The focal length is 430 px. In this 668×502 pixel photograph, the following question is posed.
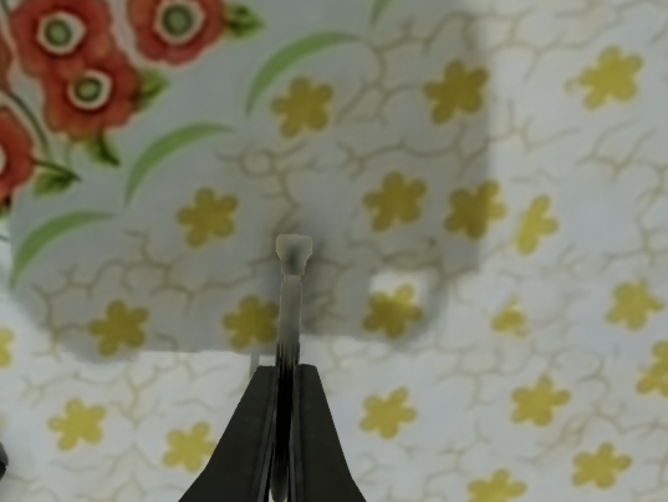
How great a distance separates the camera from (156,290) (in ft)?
0.41

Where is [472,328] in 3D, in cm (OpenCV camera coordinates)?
(4.2, 2.4, 13.8)

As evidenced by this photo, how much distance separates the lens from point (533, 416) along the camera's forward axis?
0.14m

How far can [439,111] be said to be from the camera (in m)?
0.13

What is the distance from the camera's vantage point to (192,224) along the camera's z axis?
0.410 ft

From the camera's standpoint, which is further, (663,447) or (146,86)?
(663,447)

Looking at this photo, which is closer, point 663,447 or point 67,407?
point 67,407

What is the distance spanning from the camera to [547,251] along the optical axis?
0.450 feet

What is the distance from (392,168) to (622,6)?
7.6 cm

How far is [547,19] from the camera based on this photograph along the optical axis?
129 millimetres

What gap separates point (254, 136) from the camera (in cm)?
12.4

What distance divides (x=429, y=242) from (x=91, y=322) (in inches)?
4.21

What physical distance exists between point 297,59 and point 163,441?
12.5 centimetres

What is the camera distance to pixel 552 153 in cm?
13.4

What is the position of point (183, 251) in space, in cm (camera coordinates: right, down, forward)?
(-4.6, 0.0, 12.6)

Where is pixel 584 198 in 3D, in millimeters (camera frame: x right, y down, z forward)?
(73, -15, 136)

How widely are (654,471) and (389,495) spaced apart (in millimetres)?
85

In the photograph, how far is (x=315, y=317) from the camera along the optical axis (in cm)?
13.2

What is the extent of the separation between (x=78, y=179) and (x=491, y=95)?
123 millimetres

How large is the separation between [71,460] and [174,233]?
8.3cm
